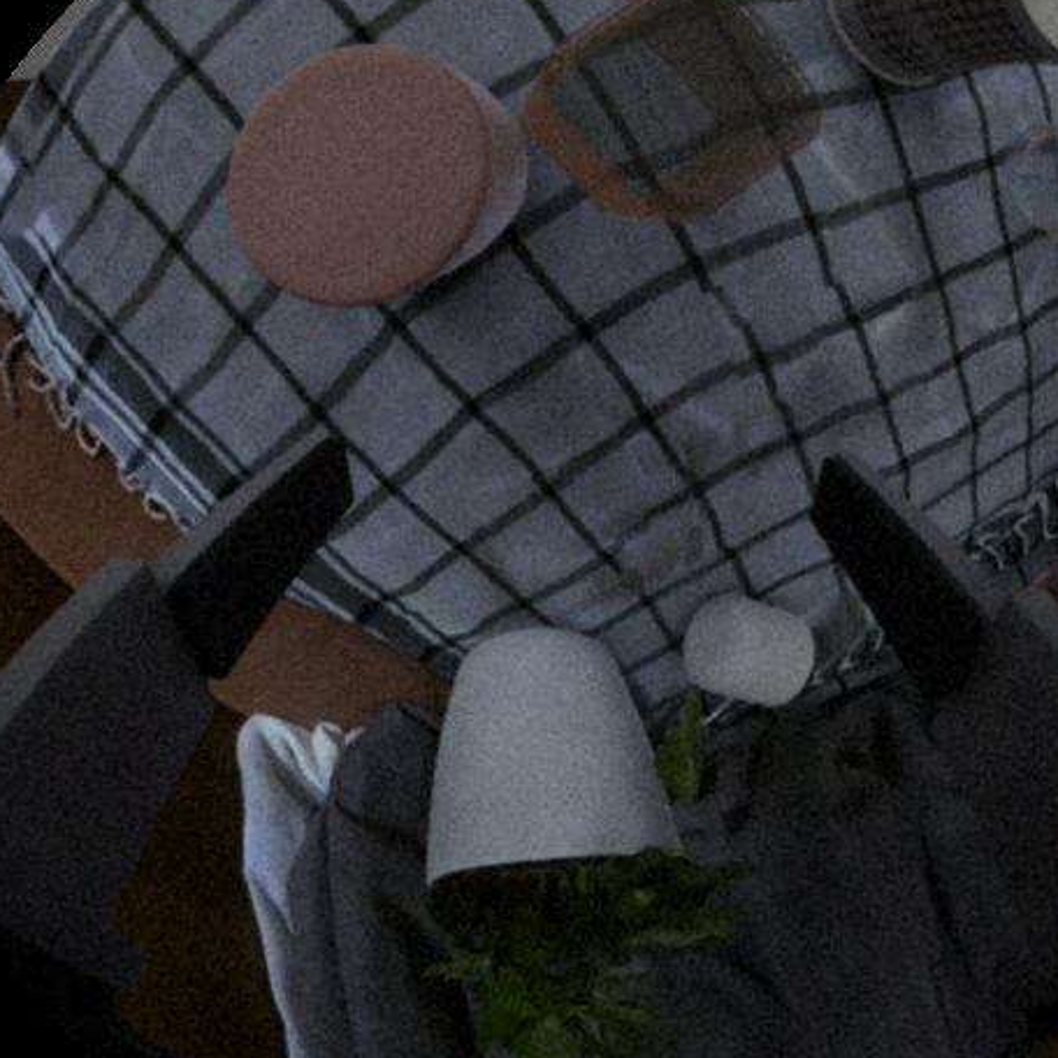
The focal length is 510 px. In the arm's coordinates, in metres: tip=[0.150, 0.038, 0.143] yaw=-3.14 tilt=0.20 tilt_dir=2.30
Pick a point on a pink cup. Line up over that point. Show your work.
Pink cup: at (446, 175)
Spot straight below the gripper: (544, 284)
Offset right in the picture ≈ -0.024 m
Offset up in the picture ≈ 0.047 m
Picture right, in the arm's axes = (cos(yaw), sin(yaw)) = (cos(-3.14), sin(-3.14)) = (-1.000, -0.002)
Picture up, in the arm's axes = (-sin(yaw), cos(yaw)) = (0.002, -1.000)
Move = offset right × picture right + offset up × picture up = -0.024 × (-1.000, -0.002) + 0.047 × (0.002, -1.000) = (0.024, -0.047) m
New position = tip + move = (0.150, 0.038) + (0.024, -0.047) = (0.174, -0.009) m
Distance to move = √(0.024² + (-0.047)²) = 0.053 m
Lined up before moving (within 0.02 m)? 0.053 ≥ 0.02, so no
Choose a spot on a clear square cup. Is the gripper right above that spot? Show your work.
Clear square cup: at (655, 124)
Spot straight below the gripper: (544, 284)
Offset right in the picture ≈ 0.020 m
Offset up in the picture ≈ 0.060 m
Picture right, in the arm's axes = (cos(yaw), sin(yaw)) = (cos(-3.14), sin(-3.14)) = (-1.000, -0.002)
Picture up, in the arm's axes = (-sin(yaw), cos(yaw)) = (0.002, -1.000)
Move = offset right × picture right + offset up × picture up = 0.020 × (-1.000, -0.002) + 0.060 × (0.002, -1.000) = (-0.020, -0.060) m
New position = tip + move = (0.150, 0.038) + (-0.020, -0.060) = (0.130, -0.022) m
Distance to move = √((-0.020)² + (-0.060)²) = 0.063 m
Lined up (within 0.02 m)? 0.063 ≥ 0.02, so no
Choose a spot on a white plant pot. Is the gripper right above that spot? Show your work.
White plant pot: at (564, 755)
Spot straight below the gripper: (544, 284)
Offset right in the picture ≈ 0.002 m
Offset up in the picture ≈ -0.193 m
Picture right, in the arm's axes = (cos(yaw), sin(yaw)) = (cos(-3.14), sin(-3.14)) = (-1.000, -0.002)
Picture up, in the arm's axes = (-sin(yaw), cos(yaw)) = (0.002, -1.000)
Move = offset right × picture right + offset up × picture up = 0.002 × (-1.000, -0.002) + (-0.193) × (0.002, -1.000) = (-0.002, 0.193) m
New position = tip + move = (0.150, 0.038) + (-0.002, 0.193) = (0.148, 0.231) m
Distance to move = √((-0.002)² + 0.193²) = 0.193 m
Lined up (within 0.02 m)? 0.193 ≥ 0.02, so no
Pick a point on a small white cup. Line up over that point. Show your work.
Small white cup: at (778, 669)
Spot straight below the gripper: (544, 284)
Offset right in the picture ≈ 0.135 m
Offset up in the picture ≈ -0.199 m
Picture right, in the arm's axes = (cos(yaw), sin(yaw)) = (cos(-3.14), sin(-3.14)) = (-1.000, -0.002)
Picture up, in the arm's axes = (-sin(yaw), cos(yaw)) = (0.002, -1.000)
Move = offset right × picture right + offset up × picture up = 0.135 × (-1.000, -0.002) + (-0.199) × (0.002, -1.000) = (-0.135, 0.199) m
New position = tip + move = (0.150, 0.038) + (-0.135, 0.199) = (0.015, 0.237) m
Distance to move = √((-0.135)² + 0.199²) = 0.240 m
Lined up before moving (within 0.02 m)? 0.240 ≥ 0.02, so no
